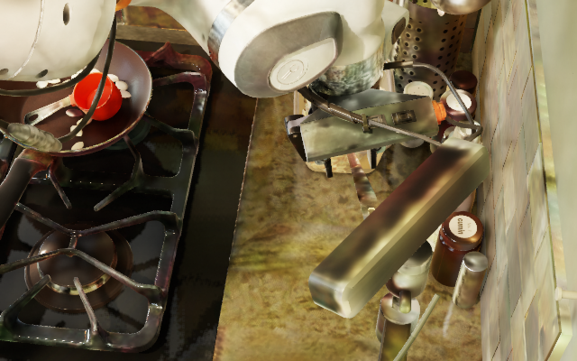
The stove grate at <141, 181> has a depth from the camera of 113 cm.
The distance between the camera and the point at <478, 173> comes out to 69 cm.
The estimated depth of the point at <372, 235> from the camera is 63 cm.
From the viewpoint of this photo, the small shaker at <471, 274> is 101 cm away.
